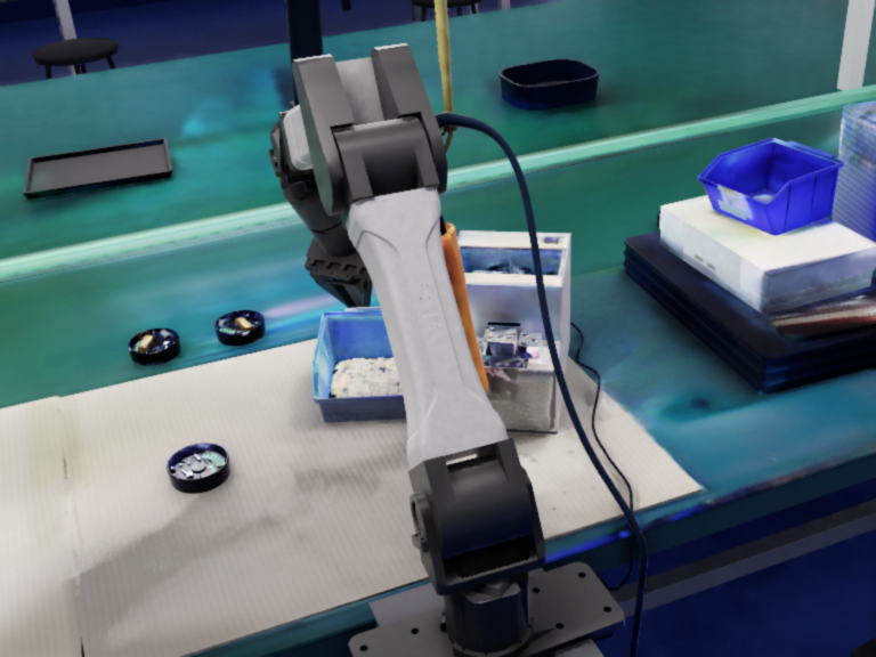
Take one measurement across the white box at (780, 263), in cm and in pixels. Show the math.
Physical size ~ 23.6 cm
Edge pixels: (660, 241), (871, 281)
Apparent size = sqrt((871 - 660)**2 + (281 - 241)**2) = 215 px
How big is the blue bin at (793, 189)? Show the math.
Physical size ~ 14.0 cm
Edge pixels: (710, 164), (832, 204)
Apparent size = sqrt((832 - 710)**2 + (204 - 164)**2) = 128 px
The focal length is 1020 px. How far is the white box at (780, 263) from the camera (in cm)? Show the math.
Distance = focal length * physical size / apparent size = 1020 * 23.6 / 215 = 112.0 cm
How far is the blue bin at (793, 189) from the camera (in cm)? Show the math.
Distance = focal length * physical size / apparent size = 1020 * 14.0 / 128 = 111.6 cm
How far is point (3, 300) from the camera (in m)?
1.299
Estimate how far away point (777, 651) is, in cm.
166.8
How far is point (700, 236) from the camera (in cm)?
113.4
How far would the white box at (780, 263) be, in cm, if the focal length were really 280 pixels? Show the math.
Distance = focal length * physical size / apparent size = 280 * 23.6 / 215 = 30.7 cm
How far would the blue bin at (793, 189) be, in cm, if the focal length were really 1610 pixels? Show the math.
Distance = focal length * physical size / apparent size = 1610 * 14.0 / 128 = 176.1 cm
